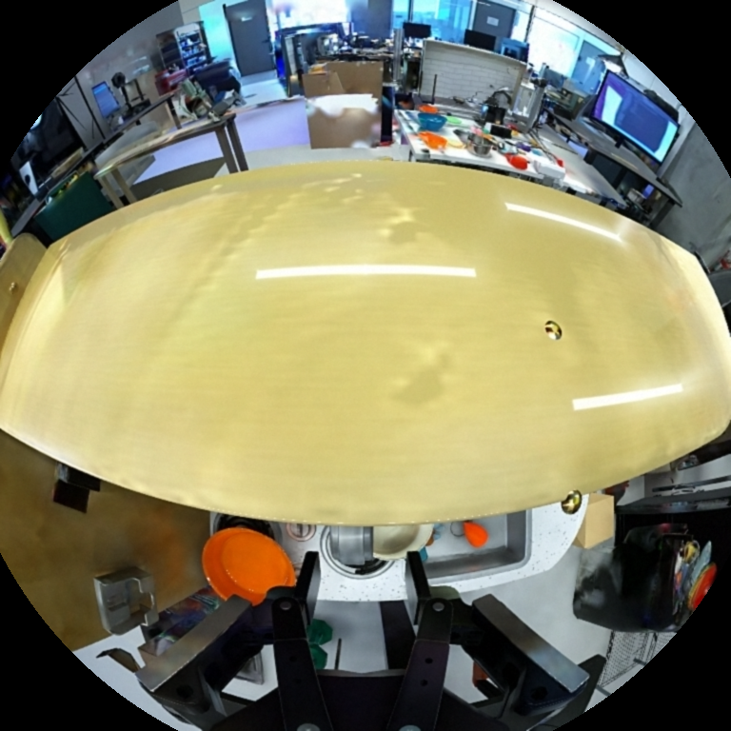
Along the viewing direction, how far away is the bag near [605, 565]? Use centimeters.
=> 62.0 cm.
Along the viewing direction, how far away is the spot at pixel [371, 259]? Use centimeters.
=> 9.4 cm.
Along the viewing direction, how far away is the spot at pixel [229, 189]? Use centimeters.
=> 11.5 cm.
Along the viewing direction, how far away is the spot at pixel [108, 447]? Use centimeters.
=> 6.8 cm.
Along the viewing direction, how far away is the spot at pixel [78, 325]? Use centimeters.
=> 8.7 cm.
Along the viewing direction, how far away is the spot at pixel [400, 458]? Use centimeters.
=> 7.0 cm.
